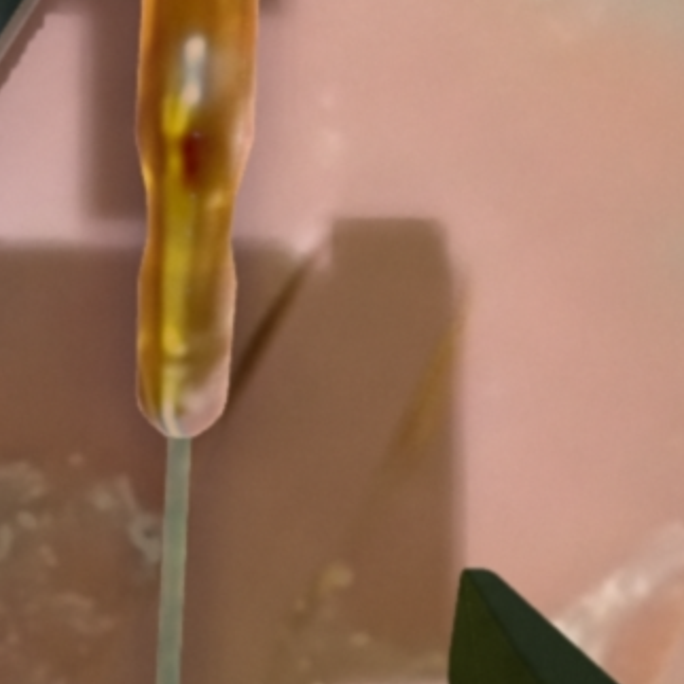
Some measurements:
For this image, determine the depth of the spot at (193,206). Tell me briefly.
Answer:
I'd say 16.0 cm.
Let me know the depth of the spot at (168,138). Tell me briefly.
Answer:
Its depth is about 15.7 cm.
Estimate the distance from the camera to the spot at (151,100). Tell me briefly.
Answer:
That's 15.8 cm.
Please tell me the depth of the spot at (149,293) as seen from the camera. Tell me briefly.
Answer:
I'd say 16.3 cm.
